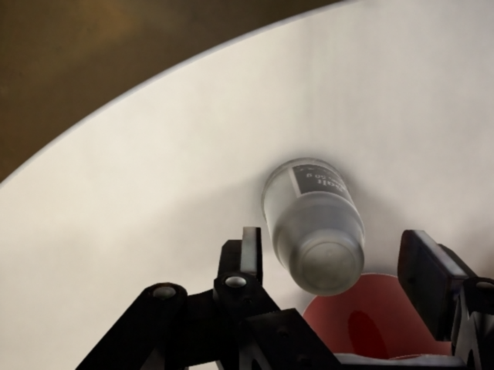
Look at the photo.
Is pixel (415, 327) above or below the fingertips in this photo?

below

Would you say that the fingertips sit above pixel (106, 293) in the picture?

yes

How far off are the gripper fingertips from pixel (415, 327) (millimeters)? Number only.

61

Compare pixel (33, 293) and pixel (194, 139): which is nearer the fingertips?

pixel (194, 139)

